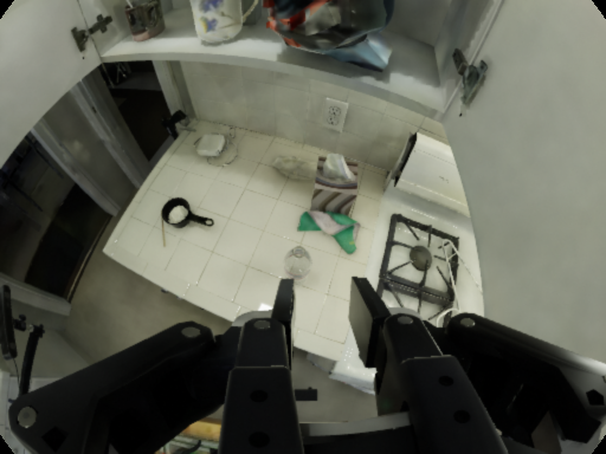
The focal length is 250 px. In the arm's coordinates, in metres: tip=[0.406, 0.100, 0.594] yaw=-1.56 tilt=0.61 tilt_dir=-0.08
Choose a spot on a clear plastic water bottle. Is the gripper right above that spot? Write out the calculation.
Clear plastic water bottle: at (292, 268)
Where the gripper would land: (293, 332)
Error right in the picture ≈ -0.006 m
Error up in the picture ≈ 0.123 m
Picture right, in the arm's axes = (cos(yaw), sin(yaw)) = (cos(-1.56), sin(-1.56)) = (0.011, -1.000)
Picture up, in the arm's axes = (-sin(yaw), cos(yaw)) = (1.000, 0.011)
Move = error right × picture right + error up × picture up = -0.006 × (0.011, -1.000) + 0.123 × (1.000, 0.011) = (0.123, 0.007) m
Target = tip + move = (0.406, 0.100) + (0.123, 0.007) = (0.529, 0.107) m
Distance to move = √(0.123² + 0.007²) = 0.123 m
Lined up (within 0.02 m)? 0.123 ≥ 0.02, so no
